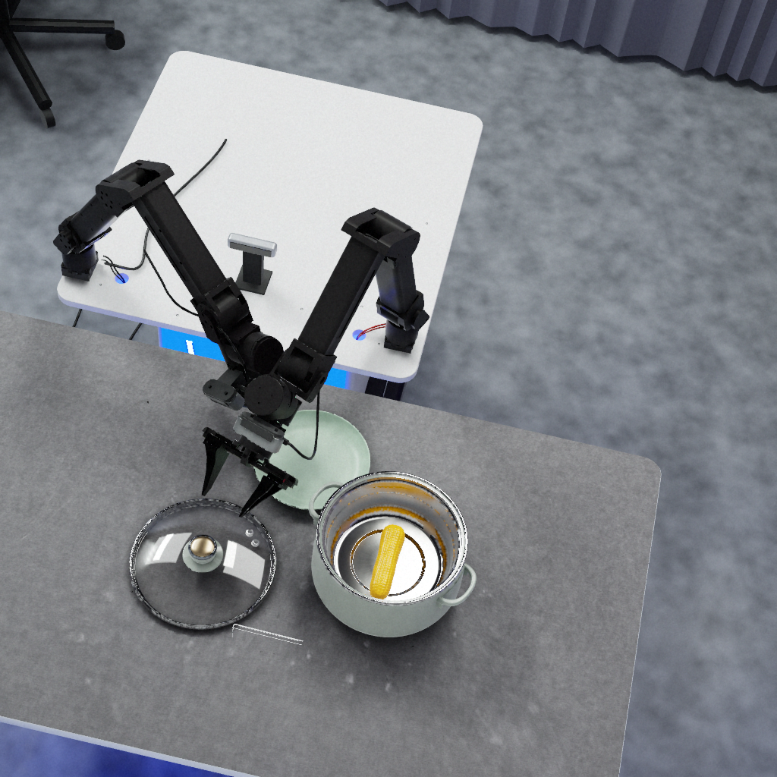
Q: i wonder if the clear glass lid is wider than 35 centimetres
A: No
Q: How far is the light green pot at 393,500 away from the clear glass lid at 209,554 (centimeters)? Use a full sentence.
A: The Euclidean distance from the light green pot at 393,500 to the clear glass lid at 209,554 measures 31 centimetres.
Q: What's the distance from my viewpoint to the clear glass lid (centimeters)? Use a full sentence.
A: The clear glass lid lies at roughly 220 centimetres from the camera.
